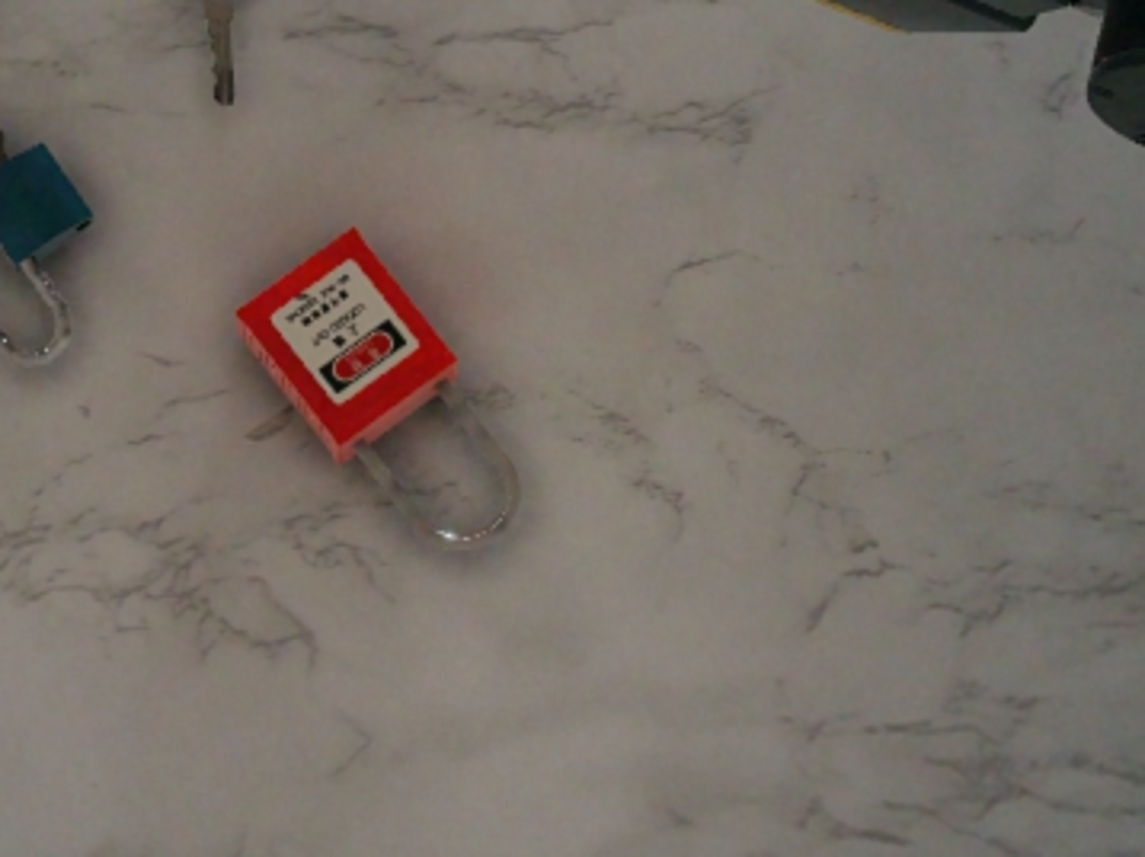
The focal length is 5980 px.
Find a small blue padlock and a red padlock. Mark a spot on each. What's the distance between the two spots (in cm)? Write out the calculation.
Small blue padlock: pixel (33, 183), depth ≈ 155.5 cm
Red padlock: pixel (359, 343), depth ≈ 153.3 cm
Gap in the image plane ≈ 9.4 cm
Depth gap = 155.5 - 153.3 = 2.2 cm
Straight-line distance = √(gap in the image plane² + depth gap²) = √(9.4² + 2.2²) = 9.7 cm
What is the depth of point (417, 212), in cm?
156.4
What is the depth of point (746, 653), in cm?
153.2
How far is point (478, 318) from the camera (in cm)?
155.6
